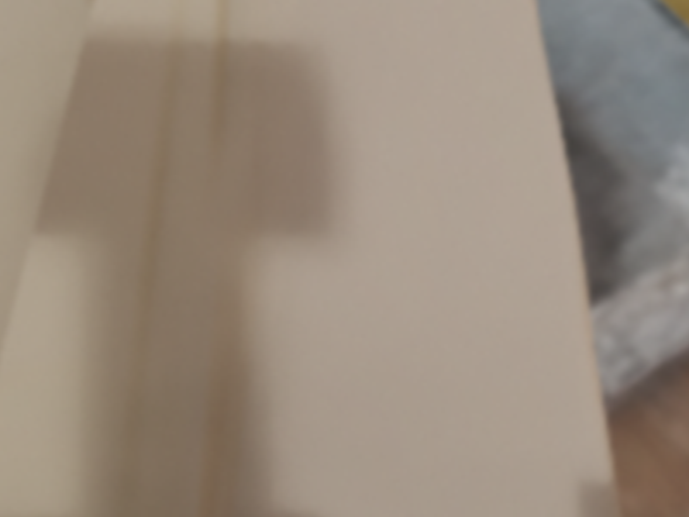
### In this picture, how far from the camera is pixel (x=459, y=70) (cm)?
14.6 centimeters

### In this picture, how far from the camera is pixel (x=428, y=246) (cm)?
12.5 centimeters

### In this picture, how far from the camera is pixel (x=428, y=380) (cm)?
11.2 centimeters

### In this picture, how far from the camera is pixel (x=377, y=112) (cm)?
14.0 centimeters

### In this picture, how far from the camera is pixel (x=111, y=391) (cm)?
10.4 centimeters

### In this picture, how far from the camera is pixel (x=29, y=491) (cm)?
9.5 centimeters

